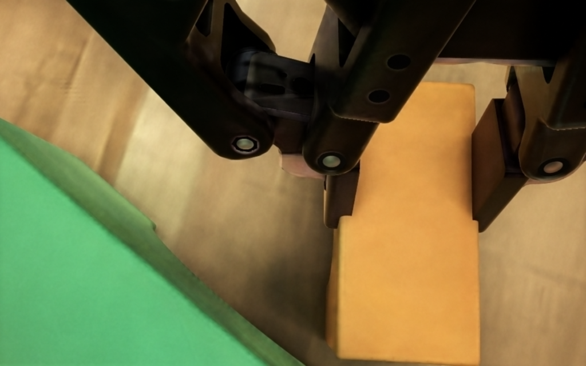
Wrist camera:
Prompt: Of the two, the surface at column 117, row 358 and the surface at column 85, row 111, which is closest to the camera?
Response: The surface at column 117, row 358.

Prompt: Which of the surface at column 423, row 205 and the surface at column 84, row 198 is at the front, depth-wise?
Response: The surface at column 84, row 198.

Prompt: Estimate the camera's range to the surface at column 268, row 137. [m]
Response: 0.117 metres.

Prompt: how far is the surface at column 423, row 205 from the surface at column 84, row 198 in real life
[m]
Response: 0.086 metres.

Prompt: does the surface at column 384, row 217 sit further than 0.2 metres away from the lens
Answer yes or no.
Response: No.

Prompt: Give me the range from the camera to the surface at column 103, row 229. [m]
Response: 0.115 metres.

